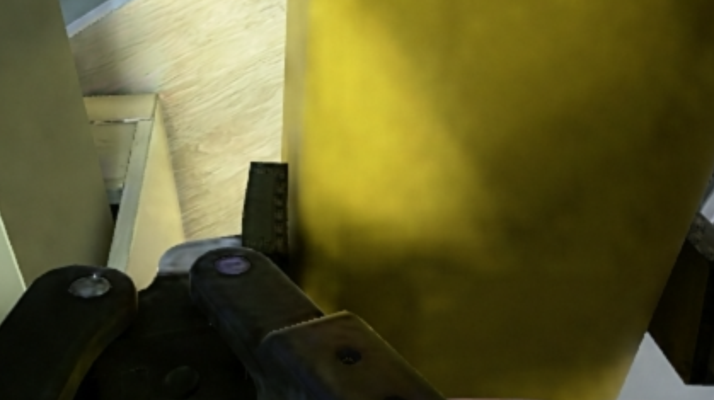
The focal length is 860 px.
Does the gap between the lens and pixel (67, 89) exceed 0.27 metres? yes
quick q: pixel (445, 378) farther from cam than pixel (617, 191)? yes
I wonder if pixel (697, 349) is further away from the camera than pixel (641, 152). yes
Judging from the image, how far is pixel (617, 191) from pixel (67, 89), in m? 0.510 metres
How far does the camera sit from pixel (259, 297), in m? 0.111 metres
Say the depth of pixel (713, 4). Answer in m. 0.096 metres
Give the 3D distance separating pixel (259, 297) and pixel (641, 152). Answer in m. 0.051 metres
